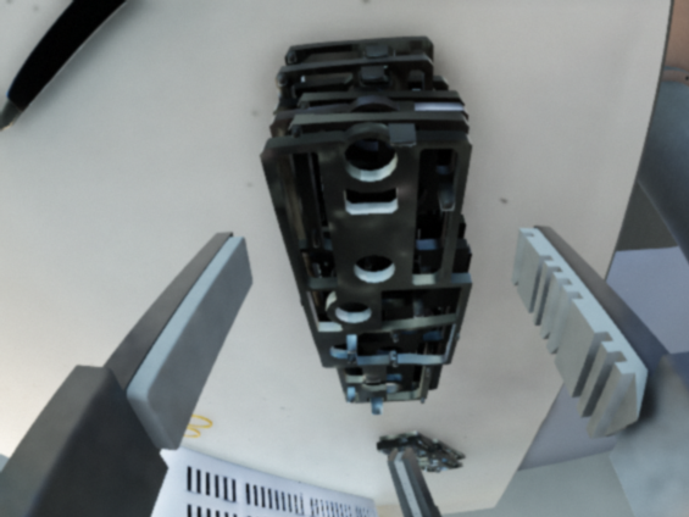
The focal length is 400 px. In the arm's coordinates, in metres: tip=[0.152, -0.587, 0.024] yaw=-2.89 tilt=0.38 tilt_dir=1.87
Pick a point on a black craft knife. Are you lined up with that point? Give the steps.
Black craft knife: pixel (71, 26)
Where the gripper would land: (382, 226)
Error right in the image ≈ -0.071 m
Error up in the image ≈ 0.050 m
Image right, in the arm's axes = (cos(yaw), sin(yaw)) = (cos(-2.89), sin(-2.89)) = (-0.969, -0.249)
Image up, in the arm's axes = (-sin(yaw), cos(yaw)) = (0.249, -0.969)
Move = error right × image right + error up × image up = -0.071 × (-0.969, -0.249) + 0.050 × (0.249, -0.969) = (0.081, -0.031) m
Target = tip + move = (0.152, -0.587) + (0.081, -0.031) = (0.233, -0.618) m
Distance to move = √(0.081² + (-0.031)²) = 0.087 m
Lined up (within 0.02 m)? 0.087 ≥ 0.02, so no
